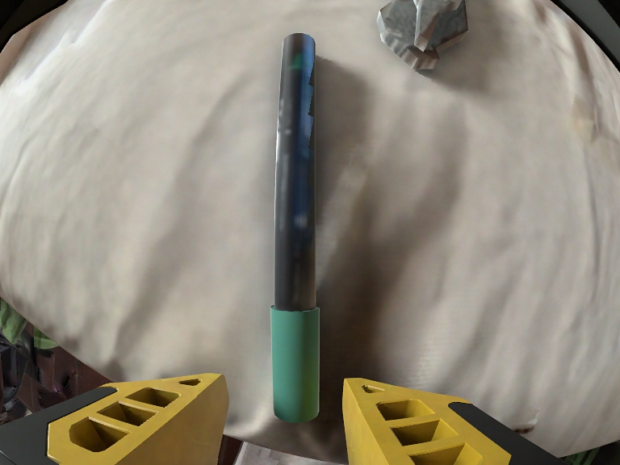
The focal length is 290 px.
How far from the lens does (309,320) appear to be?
0.268ft

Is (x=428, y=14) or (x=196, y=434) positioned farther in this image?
(x=428, y=14)

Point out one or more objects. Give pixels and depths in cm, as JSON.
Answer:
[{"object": "marker", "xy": [300, 58], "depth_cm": 9.0}]

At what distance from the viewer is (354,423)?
62 millimetres

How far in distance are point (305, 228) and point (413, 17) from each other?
10.8 centimetres

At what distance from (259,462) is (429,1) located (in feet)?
1.57

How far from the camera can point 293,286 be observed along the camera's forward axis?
8.2cm

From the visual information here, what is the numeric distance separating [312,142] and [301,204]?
22mm

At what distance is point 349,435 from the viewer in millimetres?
67

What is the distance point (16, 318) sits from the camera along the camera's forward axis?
1.190 ft

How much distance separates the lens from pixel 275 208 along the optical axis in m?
0.09

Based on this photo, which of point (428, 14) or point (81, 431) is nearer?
point (81, 431)

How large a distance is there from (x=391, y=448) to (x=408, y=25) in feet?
0.47

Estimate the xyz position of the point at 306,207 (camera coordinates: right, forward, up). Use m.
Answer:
(-0.001, 0.086, 0.007)

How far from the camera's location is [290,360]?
0.259ft

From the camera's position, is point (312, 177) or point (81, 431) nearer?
point (81, 431)

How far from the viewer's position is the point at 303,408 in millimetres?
78

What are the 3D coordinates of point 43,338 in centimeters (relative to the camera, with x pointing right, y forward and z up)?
(-53.5, 37.6, -21.3)
